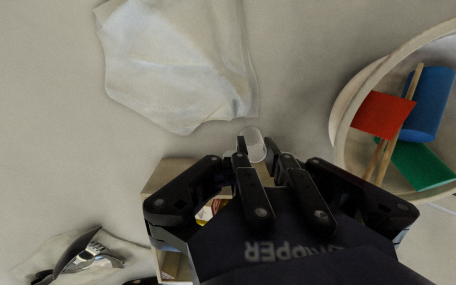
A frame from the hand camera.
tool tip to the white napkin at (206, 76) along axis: 1.6 cm
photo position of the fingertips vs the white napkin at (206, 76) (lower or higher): lower
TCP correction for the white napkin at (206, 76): 4.4 cm to the left, 6.1 cm up
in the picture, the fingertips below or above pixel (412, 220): above
